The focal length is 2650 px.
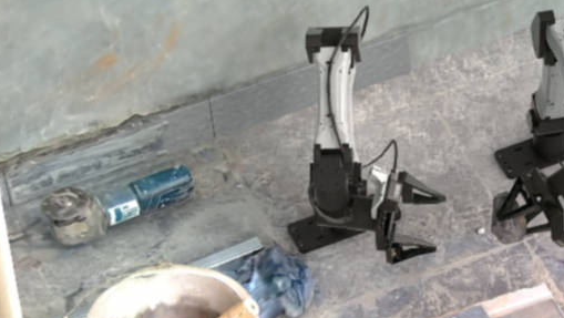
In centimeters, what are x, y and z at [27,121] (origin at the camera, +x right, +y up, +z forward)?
(-45.4, 6.7, 472.2)

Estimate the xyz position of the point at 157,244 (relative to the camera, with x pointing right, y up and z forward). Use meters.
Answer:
(-0.223, -0.153, 4.755)

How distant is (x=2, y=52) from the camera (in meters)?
4.593

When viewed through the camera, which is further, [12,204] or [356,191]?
[12,204]

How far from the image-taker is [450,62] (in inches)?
197.68

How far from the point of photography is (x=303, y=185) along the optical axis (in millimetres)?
4829

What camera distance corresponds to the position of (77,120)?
476.7 centimetres

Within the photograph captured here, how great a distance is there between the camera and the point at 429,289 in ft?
15.211

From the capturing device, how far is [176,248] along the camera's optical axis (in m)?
4.744

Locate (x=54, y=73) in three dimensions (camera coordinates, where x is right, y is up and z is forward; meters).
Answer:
(-0.401, 0.151, 4.672)

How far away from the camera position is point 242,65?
4.836 metres

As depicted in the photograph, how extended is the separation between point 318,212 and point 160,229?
51.9cm

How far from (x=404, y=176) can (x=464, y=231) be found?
1.157 feet

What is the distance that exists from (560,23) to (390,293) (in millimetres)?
578

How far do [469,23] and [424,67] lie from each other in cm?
11.7

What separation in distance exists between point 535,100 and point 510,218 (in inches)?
15.94

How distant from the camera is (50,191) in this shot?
4851 millimetres

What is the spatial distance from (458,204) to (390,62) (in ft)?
1.155

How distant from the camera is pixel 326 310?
462.0 cm
